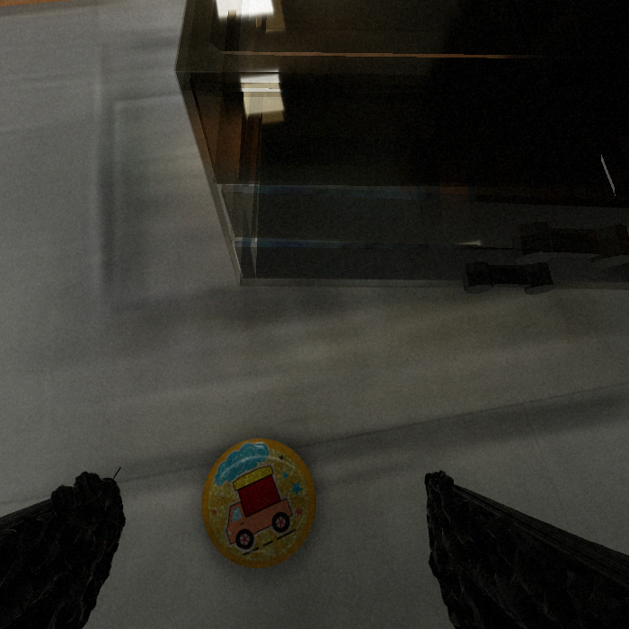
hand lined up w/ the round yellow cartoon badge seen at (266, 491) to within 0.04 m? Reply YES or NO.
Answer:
YES.
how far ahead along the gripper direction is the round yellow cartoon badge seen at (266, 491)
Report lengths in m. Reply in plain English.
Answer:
0.042 m in the pointing direction.
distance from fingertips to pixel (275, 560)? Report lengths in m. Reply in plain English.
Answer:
0.059 m away.
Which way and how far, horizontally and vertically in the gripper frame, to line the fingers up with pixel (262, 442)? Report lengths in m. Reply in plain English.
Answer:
Go 0.005 m left and 0.015 m down.
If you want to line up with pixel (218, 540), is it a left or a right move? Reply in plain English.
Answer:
Left, I think.
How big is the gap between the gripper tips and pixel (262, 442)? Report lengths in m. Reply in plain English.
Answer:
Around 0.054 m, I'd say.
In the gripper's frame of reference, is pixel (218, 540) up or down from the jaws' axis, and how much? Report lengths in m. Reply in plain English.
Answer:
Around 0.043 m down, I think.
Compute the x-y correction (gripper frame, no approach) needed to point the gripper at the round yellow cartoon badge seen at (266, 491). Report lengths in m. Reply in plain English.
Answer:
You'd move 0.004 m left and 0.028 m down.
